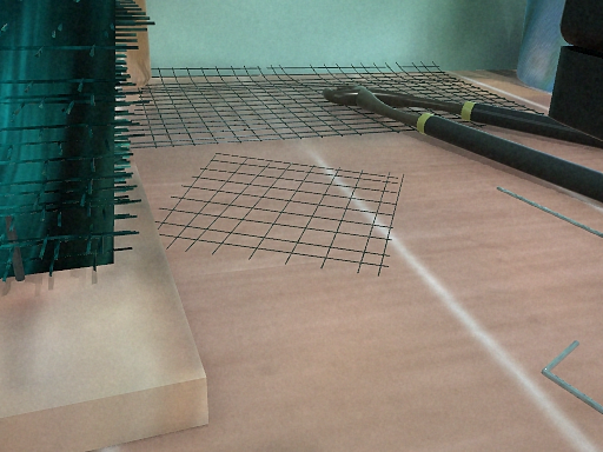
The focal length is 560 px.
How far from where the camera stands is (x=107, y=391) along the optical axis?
128mm

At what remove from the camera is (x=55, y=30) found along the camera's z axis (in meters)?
0.141

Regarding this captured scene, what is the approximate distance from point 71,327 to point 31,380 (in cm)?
2.0

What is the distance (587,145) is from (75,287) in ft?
1.064

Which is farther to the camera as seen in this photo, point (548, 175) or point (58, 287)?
point (548, 175)

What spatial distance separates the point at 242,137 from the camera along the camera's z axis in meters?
0.352

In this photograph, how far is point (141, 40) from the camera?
44.9 cm

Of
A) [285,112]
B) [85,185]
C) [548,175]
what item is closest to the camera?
[85,185]

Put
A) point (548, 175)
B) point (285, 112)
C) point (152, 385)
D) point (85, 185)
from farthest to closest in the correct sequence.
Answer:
point (285, 112) > point (548, 175) > point (85, 185) > point (152, 385)

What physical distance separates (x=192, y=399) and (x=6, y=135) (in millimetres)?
85

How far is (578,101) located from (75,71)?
13.5cm

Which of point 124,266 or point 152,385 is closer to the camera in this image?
point 152,385

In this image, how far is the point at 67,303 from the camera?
158 millimetres

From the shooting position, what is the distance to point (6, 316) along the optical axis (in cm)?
15.2

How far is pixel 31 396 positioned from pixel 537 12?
20.62 inches

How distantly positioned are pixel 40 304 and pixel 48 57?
67mm

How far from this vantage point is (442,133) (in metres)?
0.347

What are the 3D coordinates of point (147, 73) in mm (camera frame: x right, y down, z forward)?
(-127, -126, 463)

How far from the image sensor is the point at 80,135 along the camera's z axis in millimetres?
156

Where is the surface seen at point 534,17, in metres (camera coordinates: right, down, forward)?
(0.213, -0.191, 0.514)

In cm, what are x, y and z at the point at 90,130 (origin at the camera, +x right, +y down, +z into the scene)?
(-5.6, -2.5, 14.8)

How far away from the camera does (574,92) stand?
43 mm
